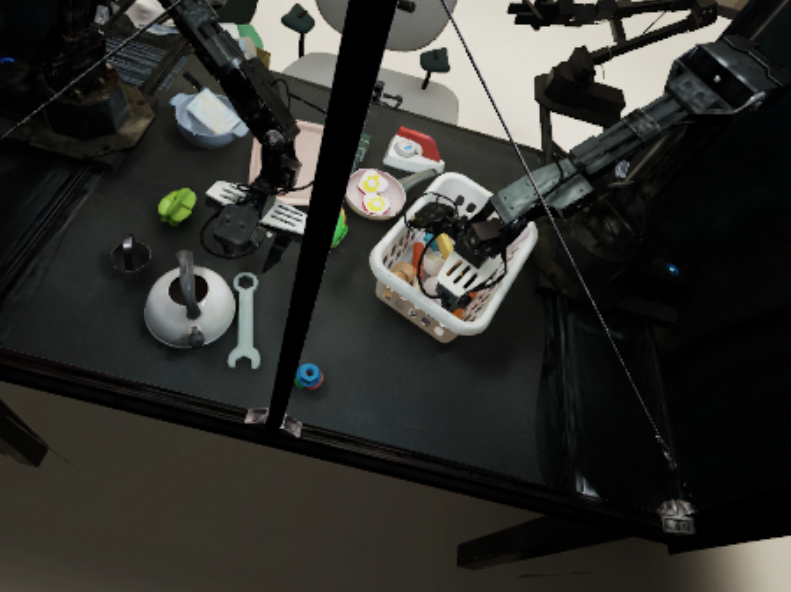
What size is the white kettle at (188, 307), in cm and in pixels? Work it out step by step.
Physical span ≈ 12.0 cm
Edge pixels: (163, 343), (215, 272)
Span in pixels = √((215 - 163)² + (343 - 272)²) = 88 px
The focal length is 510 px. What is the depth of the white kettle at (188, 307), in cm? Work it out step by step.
Depth = focal length · physical span / span in pixels = 510 · 12.0 / 88 = 69.5 cm
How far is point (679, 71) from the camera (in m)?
0.631
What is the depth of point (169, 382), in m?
0.703
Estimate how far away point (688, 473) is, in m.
0.769
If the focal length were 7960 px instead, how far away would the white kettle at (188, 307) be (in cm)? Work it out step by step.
Depth = focal length · physical span / span in pixels = 7960 · 12.0 / 88 = 1085.5 cm
